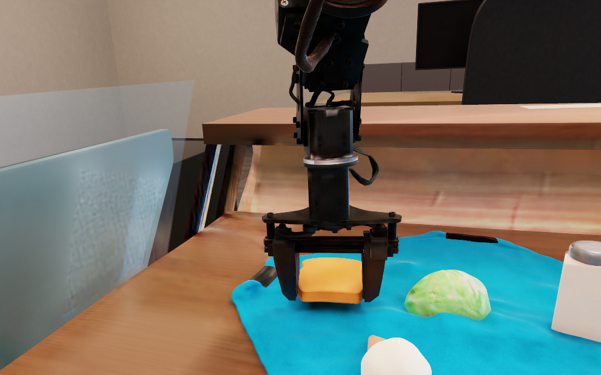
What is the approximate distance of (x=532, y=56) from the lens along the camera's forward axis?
1.422m

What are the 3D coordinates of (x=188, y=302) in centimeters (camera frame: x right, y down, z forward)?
(-9.7, 9.9, 37.8)

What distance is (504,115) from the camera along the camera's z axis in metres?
0.513

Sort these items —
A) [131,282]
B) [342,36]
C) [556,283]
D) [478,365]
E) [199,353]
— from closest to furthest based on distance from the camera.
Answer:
[342,36] → [478,365] → [199,353] → [556,283] → [131,282]

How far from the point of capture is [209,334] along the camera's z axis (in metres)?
0.331

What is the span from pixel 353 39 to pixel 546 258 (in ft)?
1.006

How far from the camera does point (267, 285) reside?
0.400 m

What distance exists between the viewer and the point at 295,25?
23.8 cm

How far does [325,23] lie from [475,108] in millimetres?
417

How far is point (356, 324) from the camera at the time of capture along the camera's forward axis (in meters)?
0.331

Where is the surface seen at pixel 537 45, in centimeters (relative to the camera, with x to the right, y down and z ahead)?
(71.4, -42.7, 140.9)

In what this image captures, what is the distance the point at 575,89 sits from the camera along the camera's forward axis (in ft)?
4.749

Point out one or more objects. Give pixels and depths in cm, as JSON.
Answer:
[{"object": "white shaker", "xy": [576, 293], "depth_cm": 30.7}, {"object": "green cabbage toy", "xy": [456, 298], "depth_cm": 32.7}, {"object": "orange bread slice toy", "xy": [316, 275], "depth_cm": 36.7}, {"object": "ice cream cone toy", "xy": [390, 365], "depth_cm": 23.7}]

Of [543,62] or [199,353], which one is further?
[543,62]

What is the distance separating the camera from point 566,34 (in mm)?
1389

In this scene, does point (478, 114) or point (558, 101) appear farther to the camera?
point (558, 101)

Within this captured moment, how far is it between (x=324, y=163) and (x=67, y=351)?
0.230 metres

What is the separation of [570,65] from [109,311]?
151.7cm
